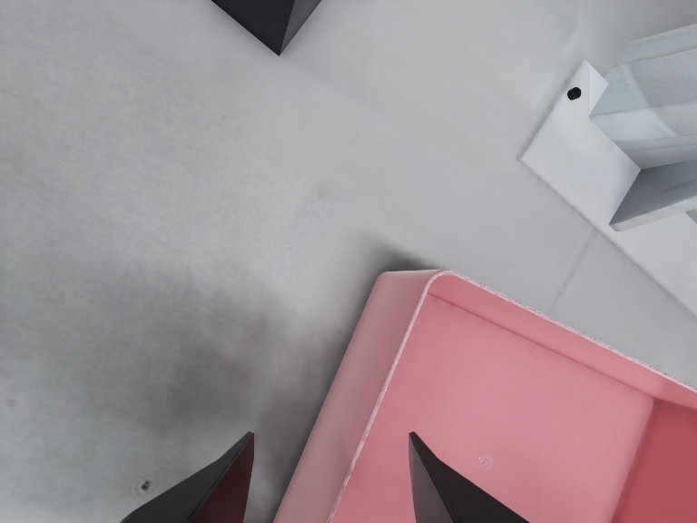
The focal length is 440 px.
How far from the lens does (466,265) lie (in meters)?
0.369

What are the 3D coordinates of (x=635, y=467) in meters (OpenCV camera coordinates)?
(0.268, 0.192, 0.415)

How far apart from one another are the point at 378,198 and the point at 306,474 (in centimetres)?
20.6

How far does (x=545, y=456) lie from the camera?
15.46 inches

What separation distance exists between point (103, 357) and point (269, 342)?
11.1cm

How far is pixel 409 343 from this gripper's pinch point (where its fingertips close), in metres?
0.172

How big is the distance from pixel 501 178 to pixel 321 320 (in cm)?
19.2

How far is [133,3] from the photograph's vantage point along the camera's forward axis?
0.296m

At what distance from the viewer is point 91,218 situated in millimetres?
293

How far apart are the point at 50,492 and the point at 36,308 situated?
4.81 inches

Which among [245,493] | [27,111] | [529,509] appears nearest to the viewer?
[245,493]

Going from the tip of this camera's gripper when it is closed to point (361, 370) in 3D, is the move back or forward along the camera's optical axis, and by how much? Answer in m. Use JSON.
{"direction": "forward", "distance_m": 0.095}

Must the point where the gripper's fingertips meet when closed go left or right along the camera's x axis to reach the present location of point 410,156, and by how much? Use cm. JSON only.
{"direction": "right", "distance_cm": 5.7}

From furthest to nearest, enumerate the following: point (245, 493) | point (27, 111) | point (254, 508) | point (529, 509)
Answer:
point (529, 509) → point (254, 508) → point (27, 111) → point (245, 493)

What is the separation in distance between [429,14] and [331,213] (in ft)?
0.585

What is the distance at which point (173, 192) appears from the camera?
0.306m

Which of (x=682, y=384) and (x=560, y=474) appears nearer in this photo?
(x=682, y=384)

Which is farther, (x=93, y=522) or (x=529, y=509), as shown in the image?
(x=529, y=509)

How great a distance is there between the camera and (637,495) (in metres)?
0.404

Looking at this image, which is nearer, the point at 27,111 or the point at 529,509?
the point at 27,111

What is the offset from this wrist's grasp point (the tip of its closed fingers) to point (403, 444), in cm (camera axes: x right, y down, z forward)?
(5.1, 6.7, 16.4)

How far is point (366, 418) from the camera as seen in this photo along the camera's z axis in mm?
246

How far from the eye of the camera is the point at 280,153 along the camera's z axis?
0.325m

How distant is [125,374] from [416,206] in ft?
0.801

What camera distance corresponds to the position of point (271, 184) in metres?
0.324

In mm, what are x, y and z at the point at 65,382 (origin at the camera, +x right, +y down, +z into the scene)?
(-186, 80, 293)

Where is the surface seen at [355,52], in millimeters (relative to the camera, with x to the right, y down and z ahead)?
(5, -159, 337)
